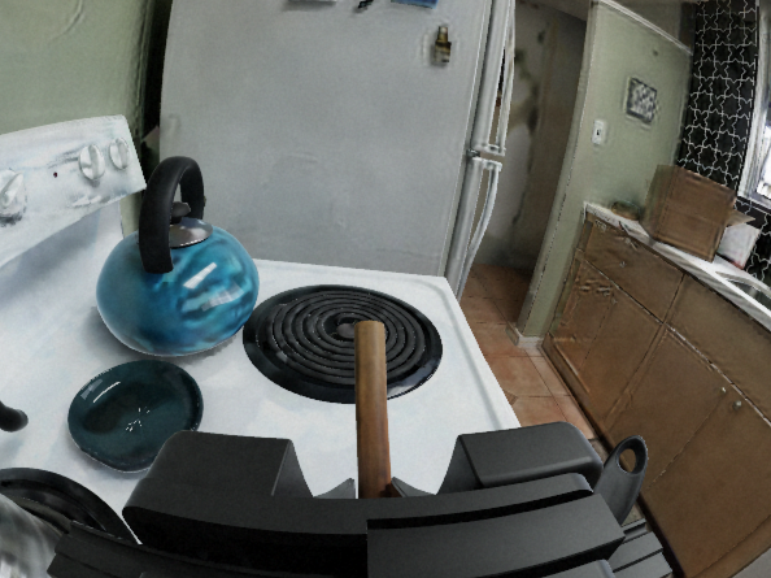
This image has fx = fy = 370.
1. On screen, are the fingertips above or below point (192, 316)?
Below
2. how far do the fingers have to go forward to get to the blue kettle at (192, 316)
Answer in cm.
19 cm
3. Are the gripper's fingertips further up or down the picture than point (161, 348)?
Down
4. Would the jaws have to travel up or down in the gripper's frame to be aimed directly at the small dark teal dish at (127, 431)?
Down
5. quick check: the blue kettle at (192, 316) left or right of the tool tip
Left
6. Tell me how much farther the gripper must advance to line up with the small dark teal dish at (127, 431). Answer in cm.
9 cm
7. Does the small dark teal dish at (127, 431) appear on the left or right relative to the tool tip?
Left
